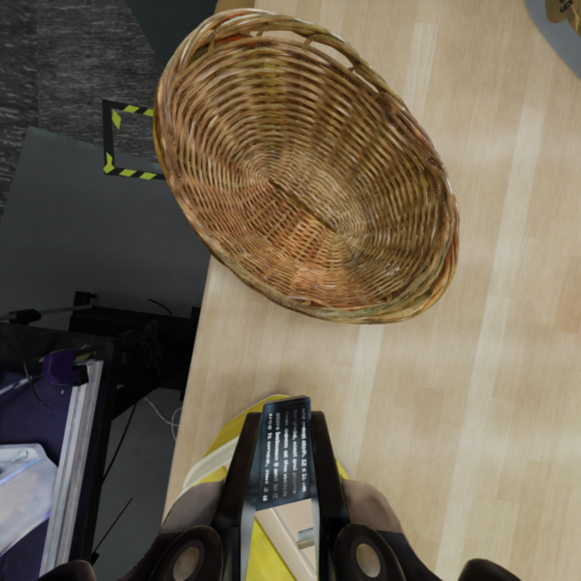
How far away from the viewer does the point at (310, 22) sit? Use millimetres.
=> 109 millimetres
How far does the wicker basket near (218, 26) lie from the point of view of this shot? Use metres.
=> 0.111 metres
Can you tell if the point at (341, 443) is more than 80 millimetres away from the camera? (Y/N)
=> Y
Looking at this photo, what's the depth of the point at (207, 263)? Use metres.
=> 1.164 metres
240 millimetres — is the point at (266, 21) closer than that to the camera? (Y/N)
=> Y
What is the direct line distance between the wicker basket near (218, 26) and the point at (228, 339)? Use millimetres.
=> 240 millimetres
